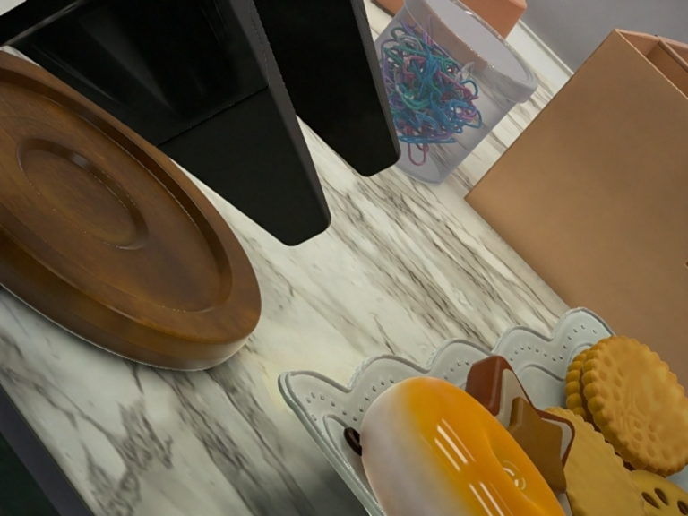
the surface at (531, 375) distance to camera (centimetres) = 58.1
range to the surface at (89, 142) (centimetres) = 50.9
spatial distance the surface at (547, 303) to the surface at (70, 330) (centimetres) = 31.7
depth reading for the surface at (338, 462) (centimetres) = 41.7
